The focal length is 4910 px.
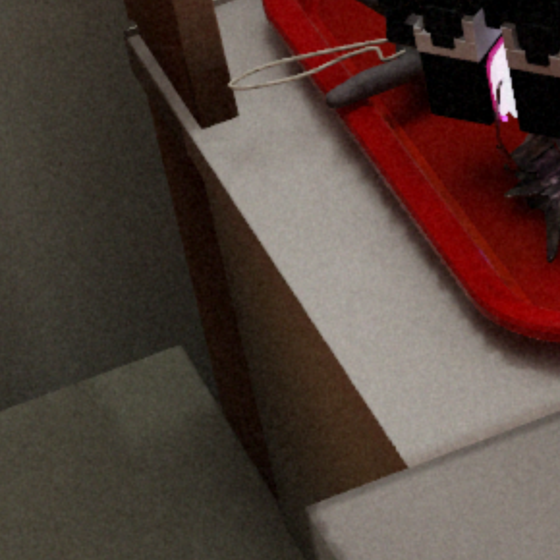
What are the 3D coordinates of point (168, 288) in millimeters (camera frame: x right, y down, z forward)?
(-50, 4, 2217)

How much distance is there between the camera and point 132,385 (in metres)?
2.115

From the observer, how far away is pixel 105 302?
86.95 inches

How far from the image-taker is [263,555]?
2.009 meters

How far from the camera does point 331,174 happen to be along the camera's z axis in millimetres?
1865

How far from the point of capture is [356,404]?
5.804ft

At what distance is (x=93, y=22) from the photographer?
2127mm

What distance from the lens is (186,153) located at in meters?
1.922

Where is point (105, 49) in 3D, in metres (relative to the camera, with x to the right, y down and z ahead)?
(-0.076, -0.100, 2.137)

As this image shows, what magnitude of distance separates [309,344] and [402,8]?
0.130 m

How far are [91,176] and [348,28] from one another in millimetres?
265

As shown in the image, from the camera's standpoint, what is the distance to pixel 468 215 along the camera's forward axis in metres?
1.823
